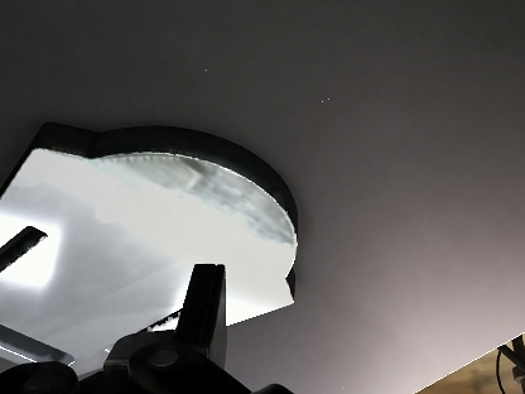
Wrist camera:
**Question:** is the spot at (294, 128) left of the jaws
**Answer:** Yes.

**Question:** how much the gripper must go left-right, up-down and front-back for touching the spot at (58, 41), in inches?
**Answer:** left by 5.0, up by 1.7, forward by 6.0

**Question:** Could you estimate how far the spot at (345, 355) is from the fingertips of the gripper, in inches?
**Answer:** 14.1

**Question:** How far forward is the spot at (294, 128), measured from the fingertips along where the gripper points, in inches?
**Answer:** 6.8

